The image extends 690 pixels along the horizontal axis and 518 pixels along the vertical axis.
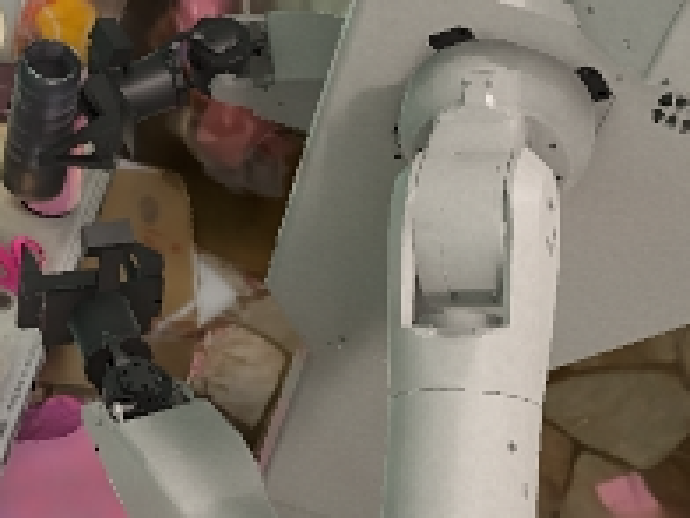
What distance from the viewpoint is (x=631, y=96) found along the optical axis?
149.6 centimetres

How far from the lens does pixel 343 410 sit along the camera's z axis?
1871mm

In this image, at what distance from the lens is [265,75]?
2.019m

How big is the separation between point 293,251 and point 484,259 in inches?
13.52

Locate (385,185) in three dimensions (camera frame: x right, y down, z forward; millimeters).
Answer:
(35, -62, 1623)

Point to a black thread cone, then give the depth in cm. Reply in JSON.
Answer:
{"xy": [36, 82], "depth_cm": 180.5}

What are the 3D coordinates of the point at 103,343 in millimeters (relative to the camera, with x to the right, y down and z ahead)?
(-210, 74, 1650)

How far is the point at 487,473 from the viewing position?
1352 millimetres

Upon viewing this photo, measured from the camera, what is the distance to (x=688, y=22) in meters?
1.373

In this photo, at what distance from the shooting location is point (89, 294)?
5.584ft

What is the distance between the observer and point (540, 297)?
4.613ft

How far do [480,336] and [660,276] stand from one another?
0.322 meters

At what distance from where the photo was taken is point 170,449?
1.548 m
